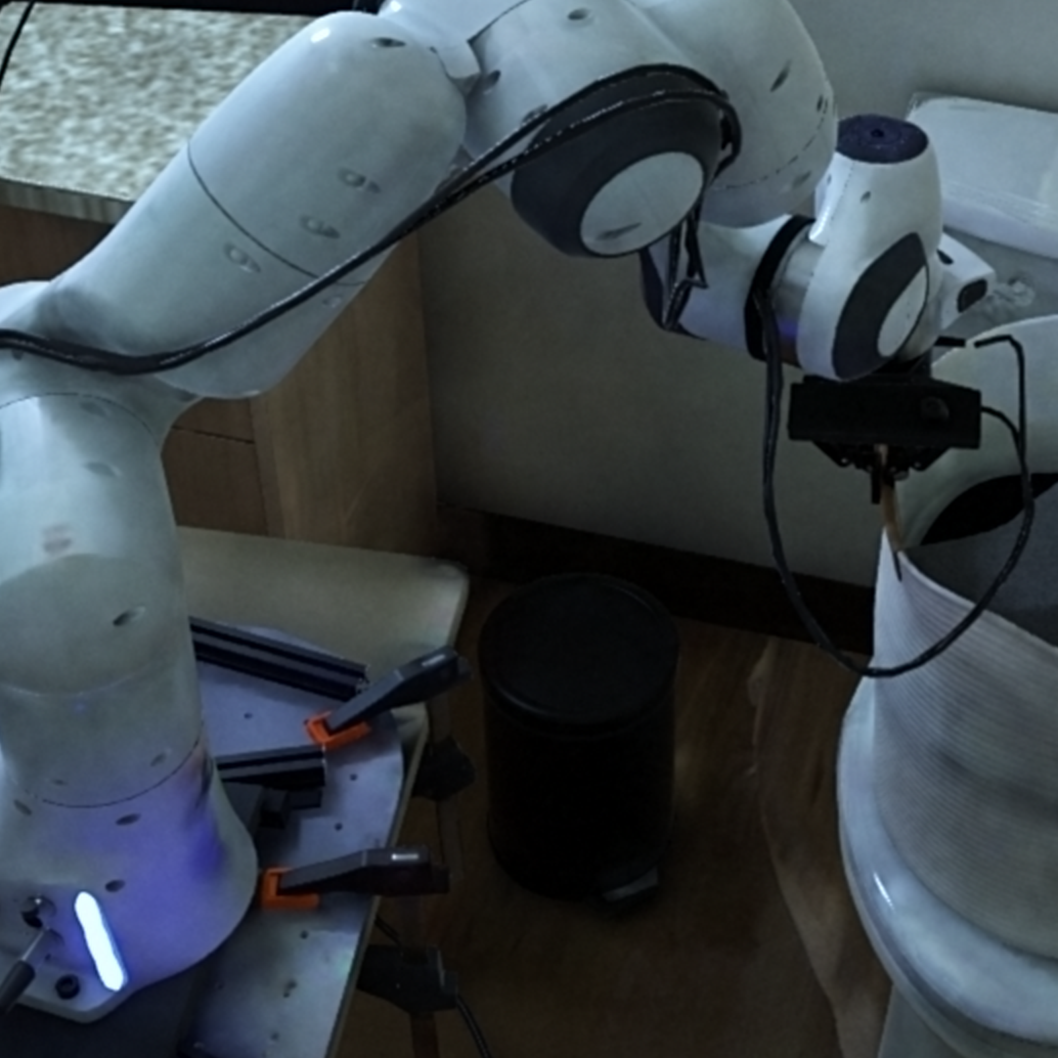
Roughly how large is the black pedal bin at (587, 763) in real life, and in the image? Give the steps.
Physical span ≈ 34.7 cm
Edge pixels: (578, 573), (578, 901)
Apparent span = 901 - 573 = 328 px
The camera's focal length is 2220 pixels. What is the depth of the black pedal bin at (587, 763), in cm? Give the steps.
Distance = focal length · physical span / apparent span = 2220 · 34.7 / 328 = 234.9 cm
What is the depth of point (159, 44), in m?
2.088
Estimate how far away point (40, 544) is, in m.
1.030
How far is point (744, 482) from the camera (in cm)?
250.7
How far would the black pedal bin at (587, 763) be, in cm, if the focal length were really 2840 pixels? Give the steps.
Distance = focal length · physical span / apparent span = 2840 · 34.7 / 328 = 300.5 cm
